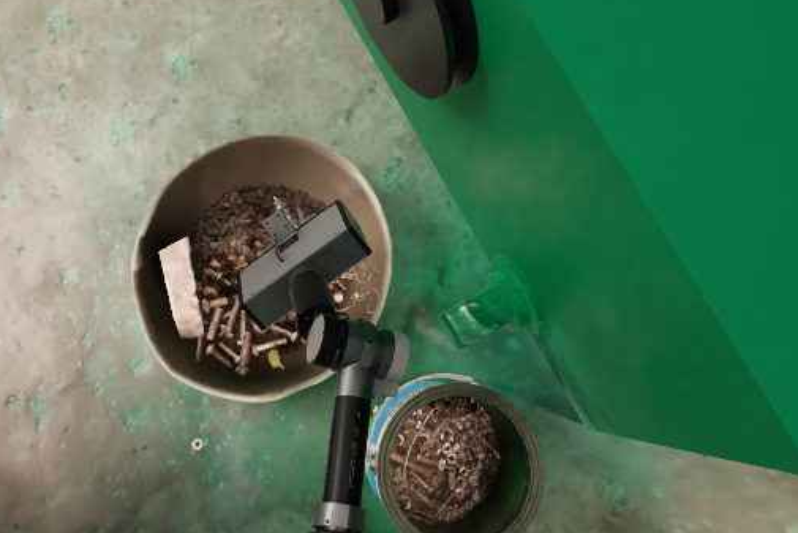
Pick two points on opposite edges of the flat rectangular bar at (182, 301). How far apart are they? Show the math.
Physical size ~ 12.5 cm
Edge pixels: (173, 243), (189, 338)
Size in pixels = sqrt((189 - 173)**2 + (338 - 243)**2) = 96 px
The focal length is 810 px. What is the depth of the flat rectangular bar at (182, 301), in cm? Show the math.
Distance = focal length * physical size / size in pixels = 810 * 12.5 / 96 = 105.5 cm
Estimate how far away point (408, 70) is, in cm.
76.8
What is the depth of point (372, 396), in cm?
76.2
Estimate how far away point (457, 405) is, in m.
1.06
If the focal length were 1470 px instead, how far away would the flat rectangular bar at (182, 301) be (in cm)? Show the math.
Distance = focal length * physical size / size in pixels = 1470 * 12.5 / 96 = 191.4 cm
